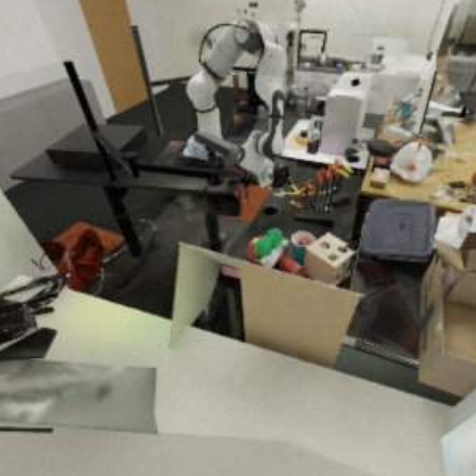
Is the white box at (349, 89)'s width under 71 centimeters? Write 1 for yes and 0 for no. 1
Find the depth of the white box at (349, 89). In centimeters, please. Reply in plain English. It's roughly 208 centimeters from the lens.
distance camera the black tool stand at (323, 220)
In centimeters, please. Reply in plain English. 144 centimeters, roughly.
